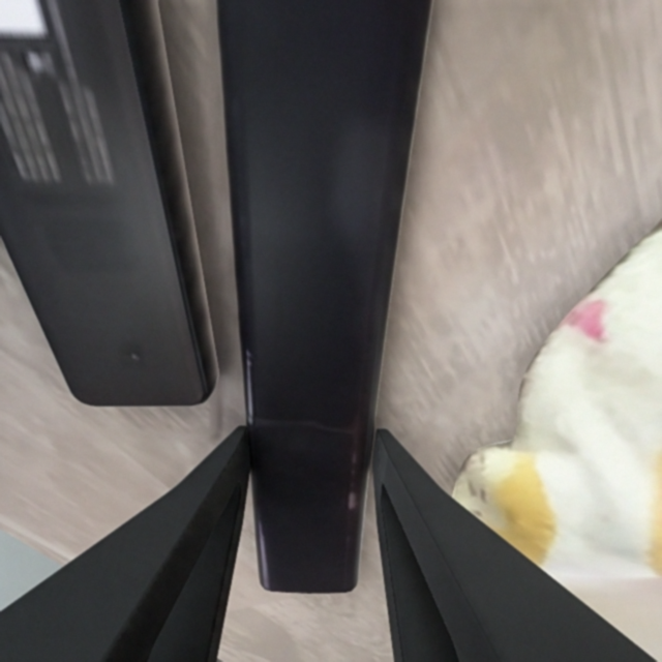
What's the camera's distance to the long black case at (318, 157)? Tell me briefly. That's 2.7in.
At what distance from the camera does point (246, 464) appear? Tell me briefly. 4.0in from the camera.
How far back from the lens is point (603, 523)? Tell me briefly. 2.9in from the camera.
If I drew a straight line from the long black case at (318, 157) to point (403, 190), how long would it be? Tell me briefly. ~0.7in
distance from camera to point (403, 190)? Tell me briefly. Depth: 2.9in.
